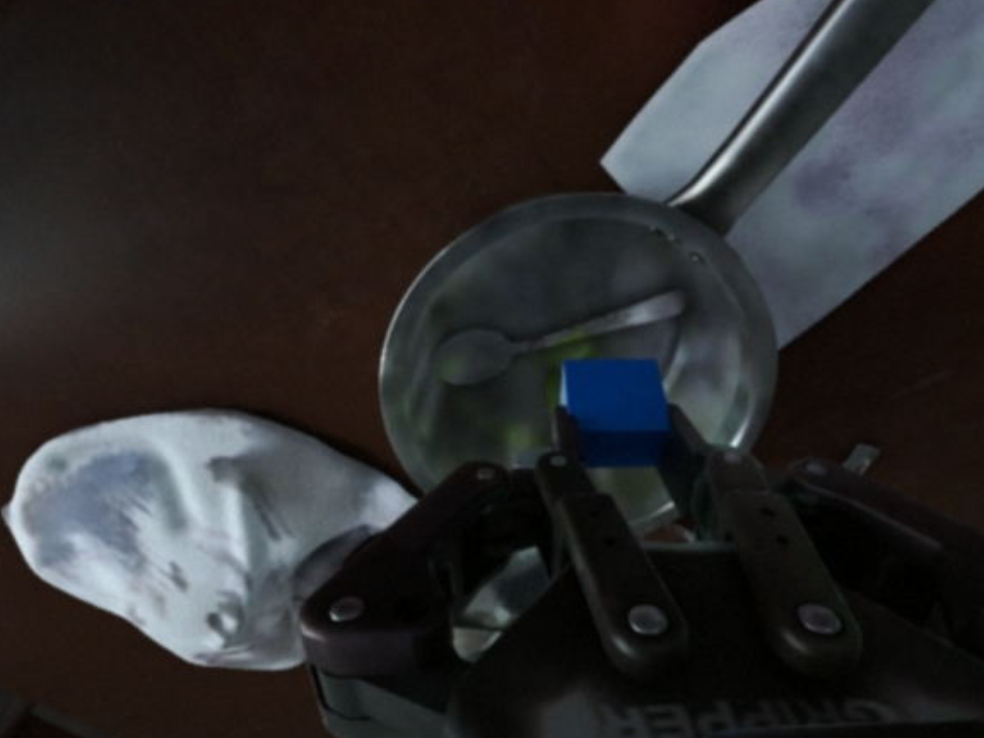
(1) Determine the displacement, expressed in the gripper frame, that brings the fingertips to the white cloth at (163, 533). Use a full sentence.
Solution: In the end effector's own frame, reaching the white cloth takes a move of 23.9 centimetres to the left, 10.6 centimetres down and 8.6 centimetres forward.
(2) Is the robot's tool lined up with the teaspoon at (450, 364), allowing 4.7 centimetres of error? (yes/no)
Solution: No.
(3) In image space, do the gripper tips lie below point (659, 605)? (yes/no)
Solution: No.
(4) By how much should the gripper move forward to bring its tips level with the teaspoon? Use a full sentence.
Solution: The fingertips would draw even with the teaspoon after a forward move of 9.9 centimetres.
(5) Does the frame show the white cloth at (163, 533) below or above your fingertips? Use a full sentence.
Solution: In the frame, the white cloth at (163, 533) is below the fingertips.
